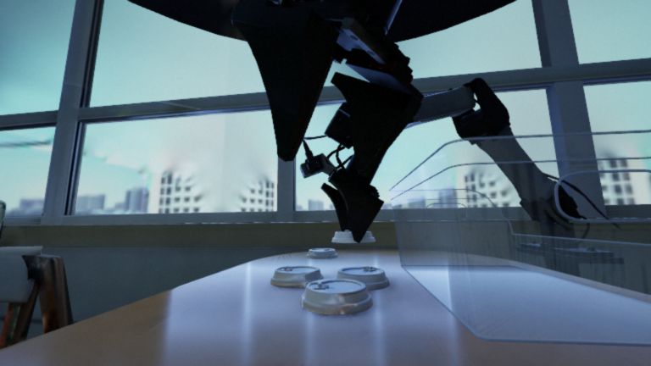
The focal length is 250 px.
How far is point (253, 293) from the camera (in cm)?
32.1
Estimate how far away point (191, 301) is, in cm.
29.3
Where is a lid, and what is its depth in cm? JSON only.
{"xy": [316, 296], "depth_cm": 25.7}
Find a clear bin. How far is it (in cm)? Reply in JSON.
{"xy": [558, 265], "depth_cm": 18.6}
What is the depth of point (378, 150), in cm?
22.2
